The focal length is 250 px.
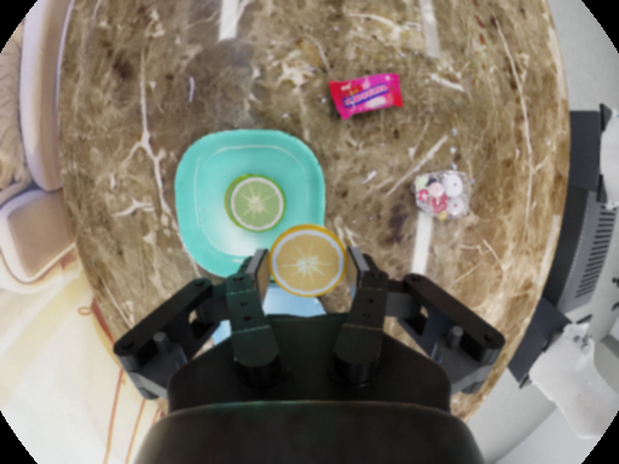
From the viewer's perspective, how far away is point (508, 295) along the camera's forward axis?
25.7cm

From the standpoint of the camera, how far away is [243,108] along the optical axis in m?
0.194

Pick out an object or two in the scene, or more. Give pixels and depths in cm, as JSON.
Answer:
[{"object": "orange citrus slice", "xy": [311, 262], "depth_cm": 15.4}, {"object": "green citrus slice", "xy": [261, 195], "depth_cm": 19.9}, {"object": "pink wrapped candy", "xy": [363, 100], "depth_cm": 18.0}]

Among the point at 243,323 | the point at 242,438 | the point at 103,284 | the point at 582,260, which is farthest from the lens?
the point at 582,260

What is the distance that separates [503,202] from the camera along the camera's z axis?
0.709 feet

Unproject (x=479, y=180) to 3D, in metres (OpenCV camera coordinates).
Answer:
(0.176, -0.053, 0.210)

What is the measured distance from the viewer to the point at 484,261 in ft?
0.786

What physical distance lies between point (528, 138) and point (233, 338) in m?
0.334

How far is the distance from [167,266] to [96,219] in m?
0.123

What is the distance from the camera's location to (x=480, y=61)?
168 millimetres

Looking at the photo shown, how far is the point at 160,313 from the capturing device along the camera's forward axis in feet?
0.267

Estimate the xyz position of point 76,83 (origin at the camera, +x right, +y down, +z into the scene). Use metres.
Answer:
(-0.298, -0.190, 0.171)

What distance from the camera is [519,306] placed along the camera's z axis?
264mm

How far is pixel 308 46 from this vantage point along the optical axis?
0.575 ft

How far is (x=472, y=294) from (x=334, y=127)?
253mm

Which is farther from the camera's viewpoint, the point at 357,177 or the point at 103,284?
the point at 103,284

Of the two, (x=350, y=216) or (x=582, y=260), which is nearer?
(x=350, y=216)

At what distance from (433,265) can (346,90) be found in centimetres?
19.5
